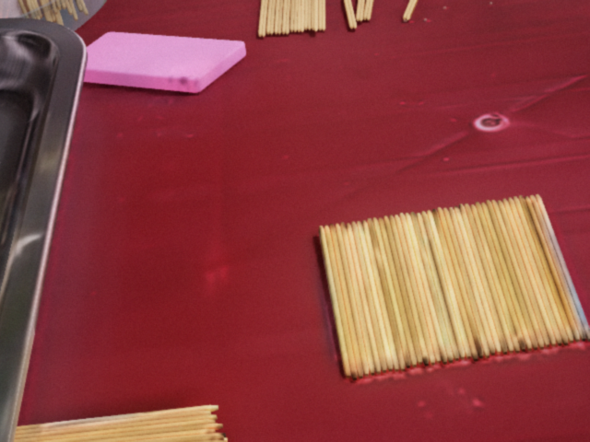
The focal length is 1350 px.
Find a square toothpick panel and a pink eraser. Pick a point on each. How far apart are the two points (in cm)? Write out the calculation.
Square toothpick panel: pixel (487, 296), depth ≈ 36.2 cm
Pink eraser: pixel (187, 63), depth ≈ 49.0 cm
Difference in the image plane ≈ 11.5 cm
Depth difference = 49.0 − 36.2 = 12.8 cm
Total distance = √(difference in the image plane² + depth difference²) = √(11.5² + 12.8²) = 17.2 cm
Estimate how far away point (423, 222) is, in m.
0.393
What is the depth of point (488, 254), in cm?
37.7
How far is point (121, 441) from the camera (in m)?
0.334
